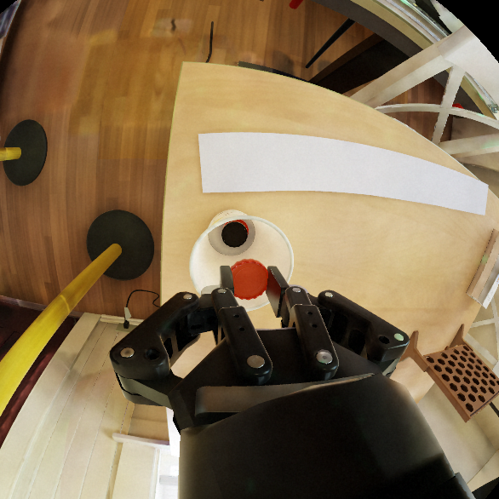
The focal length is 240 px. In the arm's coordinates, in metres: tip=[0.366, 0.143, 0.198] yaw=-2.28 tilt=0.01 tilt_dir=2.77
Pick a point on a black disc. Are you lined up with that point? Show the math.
Black disc: pixel (231, 232)
Spot straight below the gripper: (233, 235)
Error right in the image: about -0.003 m
Error up in the image: about 0.004 m
Image right, in the arm's axes = (cos(yaw), sin(yaw)) = (cos(-2.28), sin(-2.28)) = (-0.651, -0.759)
Image up, in the arm's axes = (-sin(yaw), cos(yaw)) = (0.759, -0.651)
Move = error right * image right + error up * image up = -0.003 * (-0.651, -0.759) + 0.004 * (0.759, -0.651) = (0.005, 0.000) m
New position = tip + move = (0.366, 0.143) + (0.005, 0.000) = (0.371, 0.143) m
Distance to move = sqrt(0.005^2 + 0.000^2) = 0.005 m
Lined up (within 0.02 m)? 0.005 < 0.02, so yes
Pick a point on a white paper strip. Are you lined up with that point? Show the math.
White paper strip: pixel (372, 168)
Spot straight below the gripper: (233, 235)
Error right in the image: about 0.195 m
Error up in the image: about 0.105 m
Image right, in the arm's axes = (cos(yaw), sin(yaw)) = (cos(-2.28), sin(-2.28)) = (-0.651, -0.759)
Image up, in the arm's axes = (-sin(yaw), cos(yaw)) = (0.759, -0.651)
Move = error right * image right + error up * image up = 0.195 * (-0.651, -0.759) + 0.105 * (0.759, -0.651) = (-0.047, -0.216) m
New position = tip + move = (0.366, 0.143) + (-0.047, -0.216) = (0.319, -0.073) m
Distance to move = sqrt((-0.047)^2 + (-0.216)^2) = 0.221 m
Lined up (within 0.02 m)? 0.221 >= 0.02, so no
